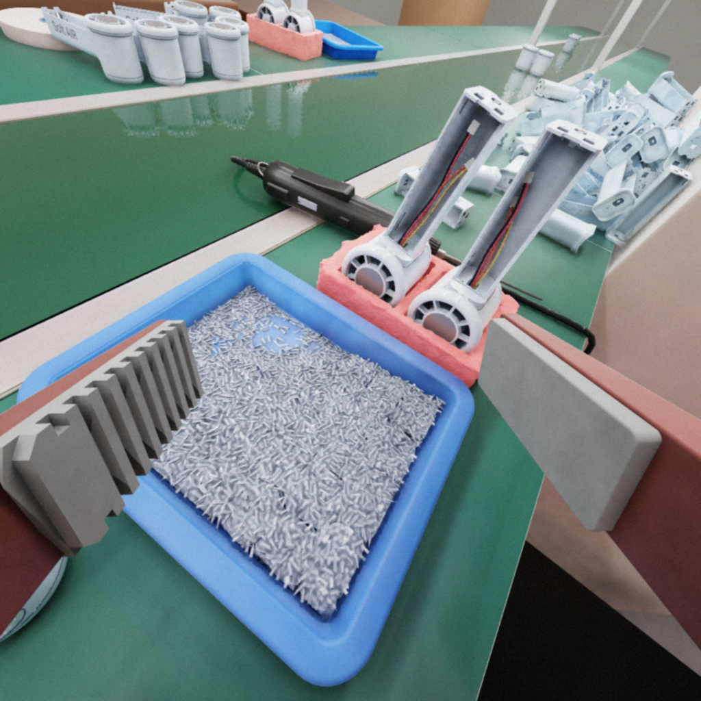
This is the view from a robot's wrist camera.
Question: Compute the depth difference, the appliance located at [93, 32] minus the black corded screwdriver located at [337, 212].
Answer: 94mm.

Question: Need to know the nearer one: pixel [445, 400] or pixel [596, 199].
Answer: Pixel [445, 400].

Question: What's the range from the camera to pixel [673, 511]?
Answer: 35mm.

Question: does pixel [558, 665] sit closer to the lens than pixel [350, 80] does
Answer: Yes.

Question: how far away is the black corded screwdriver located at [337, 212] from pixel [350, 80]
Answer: 583mm.

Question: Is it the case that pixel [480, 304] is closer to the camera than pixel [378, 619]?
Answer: No.

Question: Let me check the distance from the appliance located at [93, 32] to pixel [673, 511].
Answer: 703mm.

